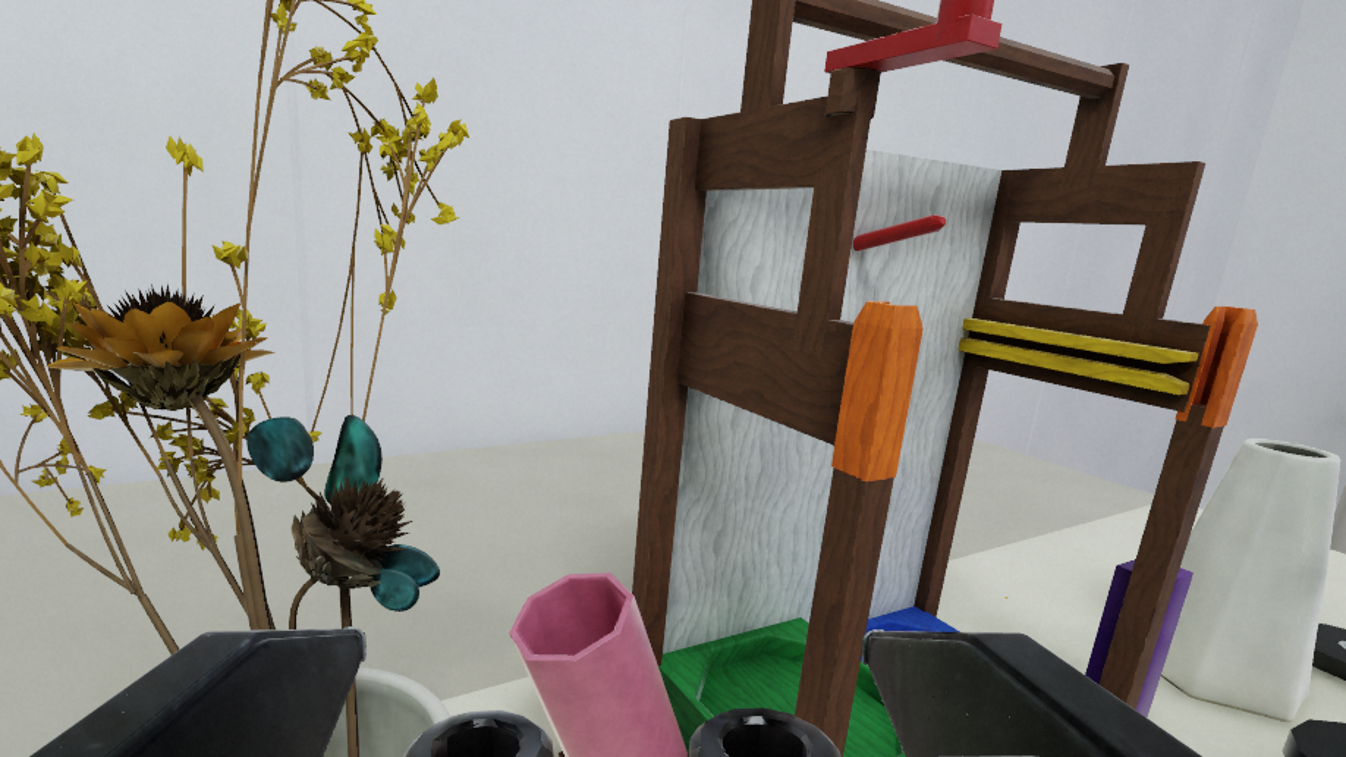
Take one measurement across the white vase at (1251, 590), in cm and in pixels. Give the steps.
Actual size ≈ 15.4 cm
Edges: (1230, 708), (1278, 440)
Size in pixels = √((1278 - 1230)² + (708 - 440)²) = 272 px
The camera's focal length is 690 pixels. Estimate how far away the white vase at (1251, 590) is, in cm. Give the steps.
Distance from the camera = focal length · actual size / size in pixels = 690 · 15.4 / 272 = 39.1 cm
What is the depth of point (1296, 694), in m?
0.376
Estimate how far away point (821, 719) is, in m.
0.221
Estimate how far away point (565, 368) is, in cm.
77.7
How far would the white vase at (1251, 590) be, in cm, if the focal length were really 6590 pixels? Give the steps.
Distance from the camera = focal length · actual size / size in pixels = 6590 · 15.4 / 272 = 373.1 cm
